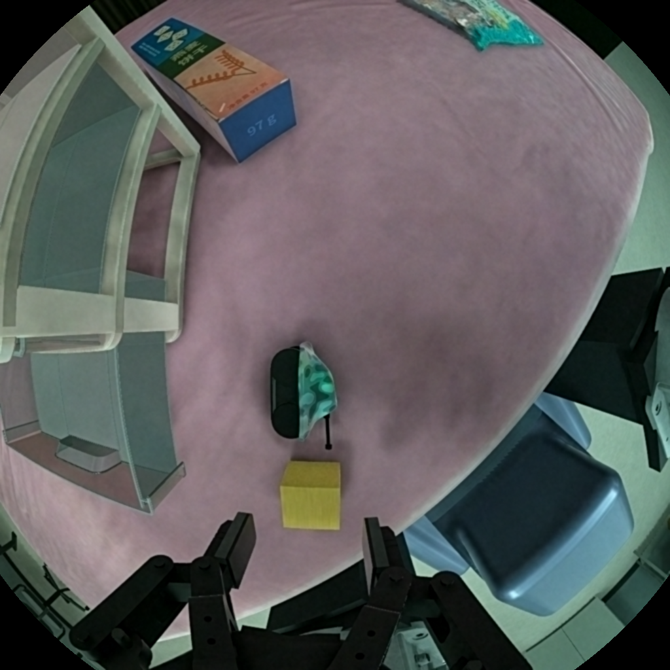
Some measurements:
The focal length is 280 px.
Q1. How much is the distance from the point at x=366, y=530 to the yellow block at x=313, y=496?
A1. Roughly 4.4 cm.

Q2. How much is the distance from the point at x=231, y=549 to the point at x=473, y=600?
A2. Roughly 9.6 cm.

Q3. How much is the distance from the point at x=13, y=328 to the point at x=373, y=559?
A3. Roughly 15.5 cm.

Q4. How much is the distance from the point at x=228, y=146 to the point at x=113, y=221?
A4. Roughly 9.1 cm.

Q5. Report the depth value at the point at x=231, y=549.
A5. Roughly 8.9 cm.

